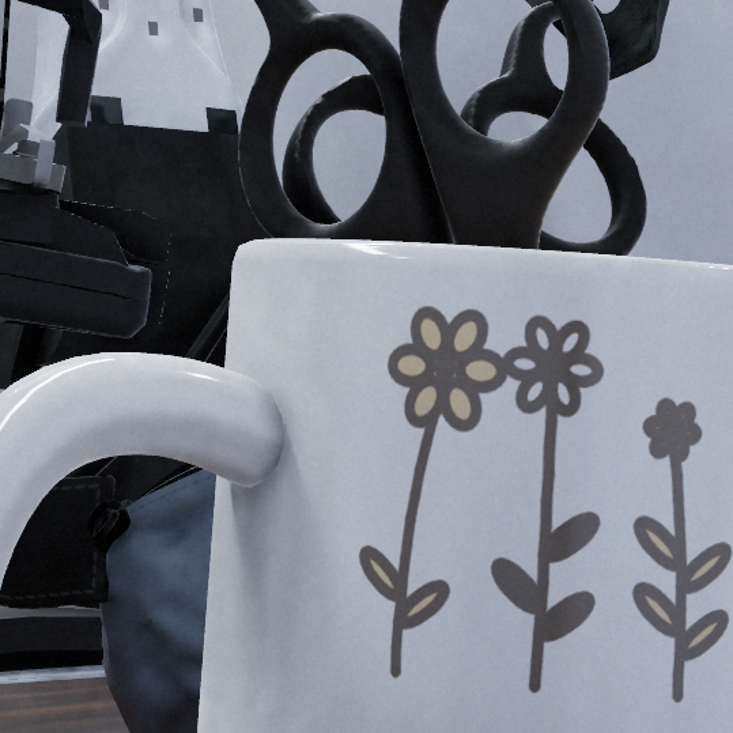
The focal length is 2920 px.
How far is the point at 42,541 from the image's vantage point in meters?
0.555

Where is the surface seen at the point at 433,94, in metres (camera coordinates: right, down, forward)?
(0.008, -0.034, 0.371)

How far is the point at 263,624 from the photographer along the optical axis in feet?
1.146

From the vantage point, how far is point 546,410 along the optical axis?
0.331 metres

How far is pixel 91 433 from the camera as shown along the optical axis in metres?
0.338

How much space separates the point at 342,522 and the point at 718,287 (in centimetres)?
5.1

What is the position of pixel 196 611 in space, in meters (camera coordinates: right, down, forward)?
(-0.032, 0.045, 0.540)

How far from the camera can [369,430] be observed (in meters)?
0.339

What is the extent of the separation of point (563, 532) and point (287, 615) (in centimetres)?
3.6

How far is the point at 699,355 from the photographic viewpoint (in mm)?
333

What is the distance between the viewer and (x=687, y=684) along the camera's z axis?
0.333 metres

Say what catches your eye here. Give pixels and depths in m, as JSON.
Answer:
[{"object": "patterned white mug", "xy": [525, 588], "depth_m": 0.331}, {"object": "black handled scissors", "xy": [414, 184], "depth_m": 0.371}]

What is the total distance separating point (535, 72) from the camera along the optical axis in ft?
1.366
